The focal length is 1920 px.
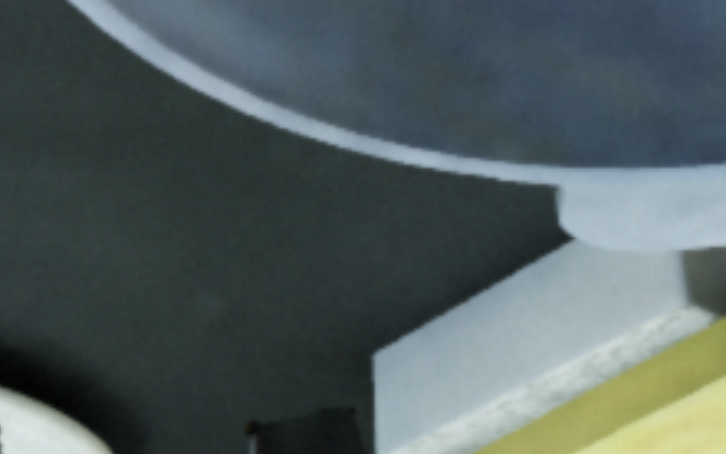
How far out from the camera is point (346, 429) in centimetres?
11.9

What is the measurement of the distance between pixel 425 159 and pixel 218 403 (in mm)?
176

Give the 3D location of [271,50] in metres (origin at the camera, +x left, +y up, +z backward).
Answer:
(0.009, 0.017, -0.181)

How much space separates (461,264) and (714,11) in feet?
0.395

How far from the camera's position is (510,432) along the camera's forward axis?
1.041 ft

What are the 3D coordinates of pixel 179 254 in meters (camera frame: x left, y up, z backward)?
(0.030, -0.005, -0.308)

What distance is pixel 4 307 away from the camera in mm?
321

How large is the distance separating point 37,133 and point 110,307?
0.175 feet

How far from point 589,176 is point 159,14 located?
4.7 cm

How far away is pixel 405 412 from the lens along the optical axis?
0.324 meters

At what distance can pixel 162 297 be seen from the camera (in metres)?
0.320

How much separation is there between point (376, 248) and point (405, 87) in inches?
4.74

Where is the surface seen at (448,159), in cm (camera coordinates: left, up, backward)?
(-0.8, 0.6, -18.6)

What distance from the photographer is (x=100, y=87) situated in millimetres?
267

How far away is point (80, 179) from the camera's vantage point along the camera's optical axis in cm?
28.8

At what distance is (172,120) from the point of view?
0.902 feet

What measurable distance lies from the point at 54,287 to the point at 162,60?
151 millimetres

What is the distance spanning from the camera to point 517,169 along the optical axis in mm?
188
